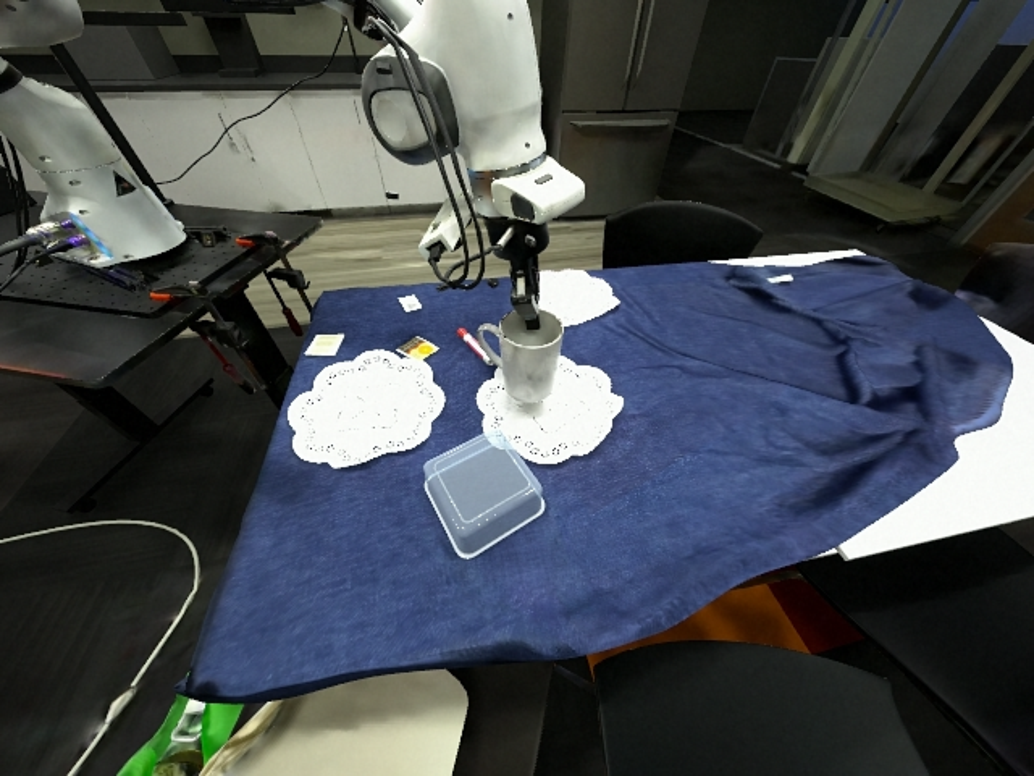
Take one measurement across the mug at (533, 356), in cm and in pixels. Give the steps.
Real size ≈ 13.6 cm
Opposite edges: (508, 313), (552, 389)
Size in the image = √((552 - 508)² + (389 - 313)²) = 88 px
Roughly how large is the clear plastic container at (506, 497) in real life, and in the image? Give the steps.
Real size ≈ 13.9 cm
Opposite edges: (437, 515), (529, 469)
Size in the image = √((529 - 437)² + (515 - 469)²) = 103 px
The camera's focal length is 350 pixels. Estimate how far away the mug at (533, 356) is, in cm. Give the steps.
Depth = focal length · real size / size in the image = 350 · 13.6 / 88 = 54.1 cm
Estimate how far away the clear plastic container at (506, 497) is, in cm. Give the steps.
Depth = focal length · real size / size in the image = 350 · 13.9 / 103 = 47.2 cm
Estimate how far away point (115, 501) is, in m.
1.249
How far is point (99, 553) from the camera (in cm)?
113.0
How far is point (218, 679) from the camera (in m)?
0.353
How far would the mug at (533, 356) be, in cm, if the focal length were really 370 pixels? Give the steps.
Depth = focal length · real size / size in the image = 370 · 13.6 / 88 = 57.2 cm
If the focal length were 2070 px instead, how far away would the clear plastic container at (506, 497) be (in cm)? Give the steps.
Depth = focal length · real size / size in the image = 2070 · 13.9 / 103 = 279.3 cm
